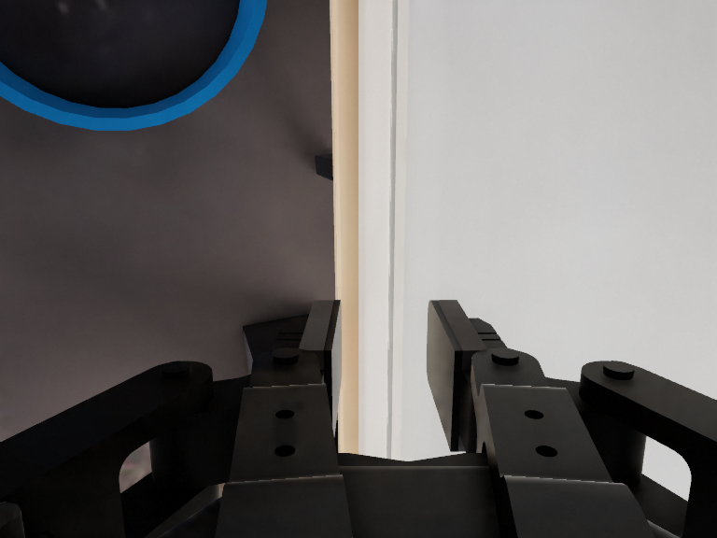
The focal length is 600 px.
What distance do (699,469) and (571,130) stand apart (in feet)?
0.48

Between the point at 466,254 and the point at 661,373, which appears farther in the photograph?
the point at 661,373

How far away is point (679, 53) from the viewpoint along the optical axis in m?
0.21

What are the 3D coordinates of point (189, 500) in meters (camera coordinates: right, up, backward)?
(-0.029, -0.039, -0.101)

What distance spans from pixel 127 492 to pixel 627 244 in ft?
0.63

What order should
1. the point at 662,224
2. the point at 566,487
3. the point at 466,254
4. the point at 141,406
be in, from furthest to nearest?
the point at 662,224, the point at 466,254, the point at 141,406, the point at 566,487

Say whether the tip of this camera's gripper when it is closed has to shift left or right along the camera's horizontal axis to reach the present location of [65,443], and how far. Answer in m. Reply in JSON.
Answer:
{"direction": "left", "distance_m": 0.047}

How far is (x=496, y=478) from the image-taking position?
6.8 cm

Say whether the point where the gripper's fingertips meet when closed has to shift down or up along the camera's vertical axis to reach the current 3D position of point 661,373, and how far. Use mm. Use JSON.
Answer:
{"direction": "down", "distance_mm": 24}

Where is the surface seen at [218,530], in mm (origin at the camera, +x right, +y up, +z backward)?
(-12, -23, -53)

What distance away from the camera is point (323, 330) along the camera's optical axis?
12.7 centimetres

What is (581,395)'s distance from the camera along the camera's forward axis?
0.342 ft

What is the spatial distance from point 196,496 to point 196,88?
0.59m

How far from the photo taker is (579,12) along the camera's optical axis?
0.20m

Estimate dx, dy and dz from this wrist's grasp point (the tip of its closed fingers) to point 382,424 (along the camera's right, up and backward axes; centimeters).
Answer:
(0.1, -2.9, -3.6)

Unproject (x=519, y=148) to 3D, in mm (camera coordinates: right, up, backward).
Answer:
(55, 41, -202)

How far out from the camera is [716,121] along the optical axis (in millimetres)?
224

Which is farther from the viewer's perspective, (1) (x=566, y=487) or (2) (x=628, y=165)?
(2) (x=628, y=165)

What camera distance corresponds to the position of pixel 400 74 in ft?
0.60

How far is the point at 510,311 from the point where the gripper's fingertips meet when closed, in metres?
0.08

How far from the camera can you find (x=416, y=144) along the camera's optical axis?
0.19 metres

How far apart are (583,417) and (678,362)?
174 millimetres

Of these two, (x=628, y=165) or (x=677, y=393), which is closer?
(x=677, y=393)

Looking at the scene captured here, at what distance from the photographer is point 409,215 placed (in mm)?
196

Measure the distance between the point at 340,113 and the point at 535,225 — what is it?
8.5 cm

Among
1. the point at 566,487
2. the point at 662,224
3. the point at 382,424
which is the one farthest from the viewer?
the point at 662,224

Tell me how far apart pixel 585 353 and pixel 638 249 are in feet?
0.14
